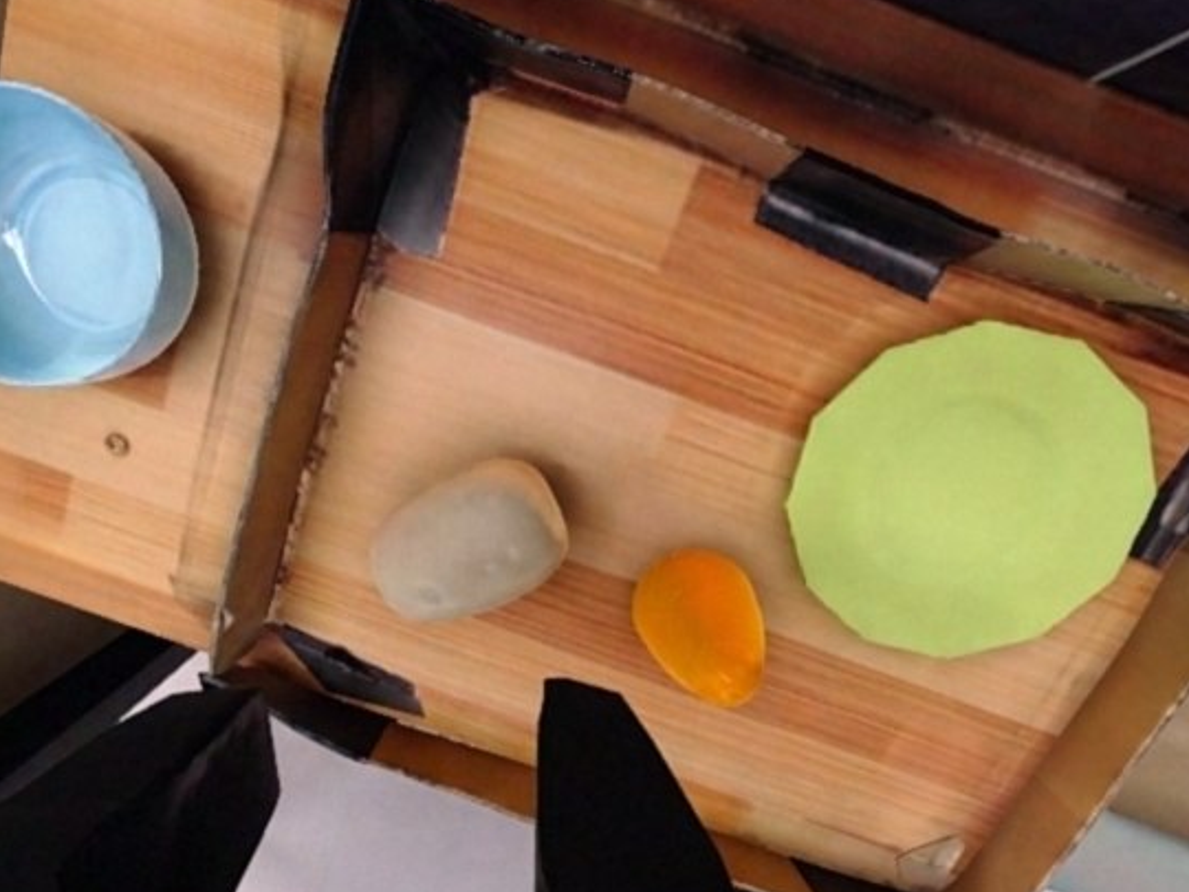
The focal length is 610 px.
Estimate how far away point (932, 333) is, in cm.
17.1
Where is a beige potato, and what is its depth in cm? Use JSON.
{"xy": [441, 538], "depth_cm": 15.3}
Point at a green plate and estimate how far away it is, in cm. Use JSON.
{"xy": [1016, 496], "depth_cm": 17.7}
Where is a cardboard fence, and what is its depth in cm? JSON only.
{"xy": [379, 60], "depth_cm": 15.0}
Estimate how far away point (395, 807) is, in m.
0.849
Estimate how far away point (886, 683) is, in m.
0.195
